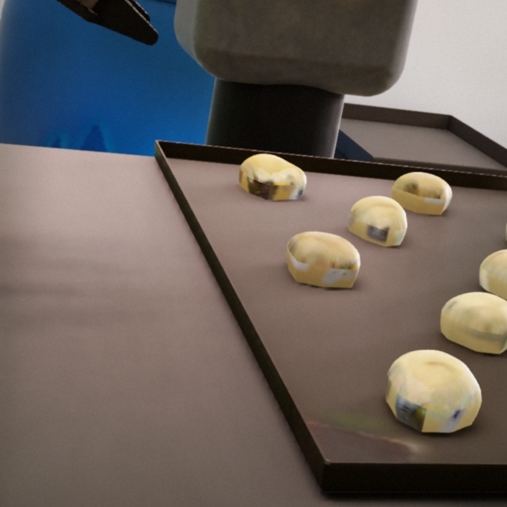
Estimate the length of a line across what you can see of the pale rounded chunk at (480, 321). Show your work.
Real size ≈ 3.2 cm
Edges: (469, 348), (492, 294)
Size in the image = √((492 - 469)² + (348 - 294)²) = 59 px
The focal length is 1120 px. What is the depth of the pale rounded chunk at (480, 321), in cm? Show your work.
Distance from the camera = focal length · real size / size in the image = 1120 · 3.2 / 59 = 60.7 cm
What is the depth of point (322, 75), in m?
1.04
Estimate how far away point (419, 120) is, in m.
2.75
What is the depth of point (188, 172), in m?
0.81
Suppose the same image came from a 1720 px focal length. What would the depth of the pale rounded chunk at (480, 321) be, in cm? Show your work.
Distance from the camera = focal length · real size / size in the image = 1720 · 3.2 / 59 = 93.3 cm
